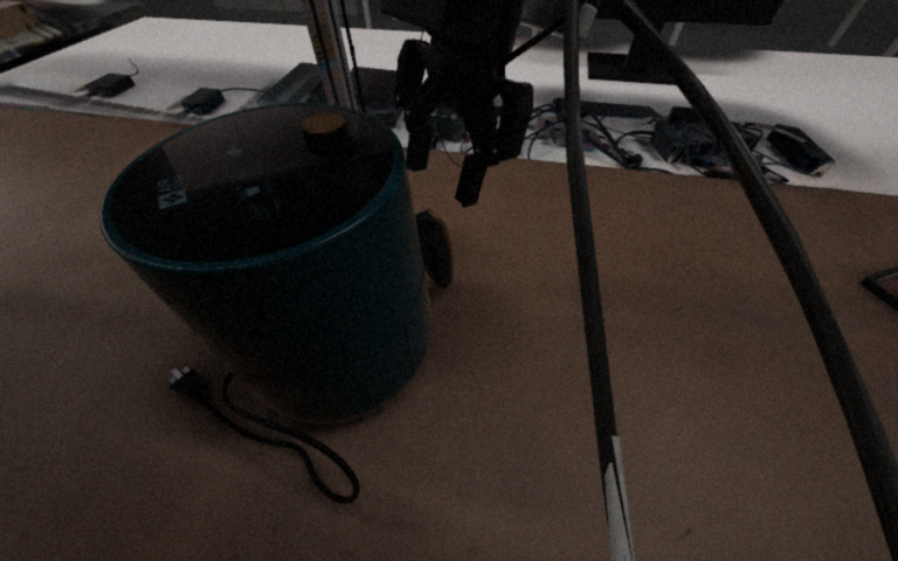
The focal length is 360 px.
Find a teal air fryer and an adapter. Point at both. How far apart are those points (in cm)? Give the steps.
Teal air fryer: pixel (233, 221), depth ≈ 22.5 cm
Adapter: pixel (202, 98), depth ≈ 88.1 cm
Difference across the image ≈ 62.9 cm
Depth difference = 88.1 − 22.5 = 65.6 cm
Straight-line distance = √(difference across the image² + depth difference²) = √(62.9² + 65.6²) = 90.9 cm
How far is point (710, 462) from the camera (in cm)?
36.5
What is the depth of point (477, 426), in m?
0.392
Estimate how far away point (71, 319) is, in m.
0.493
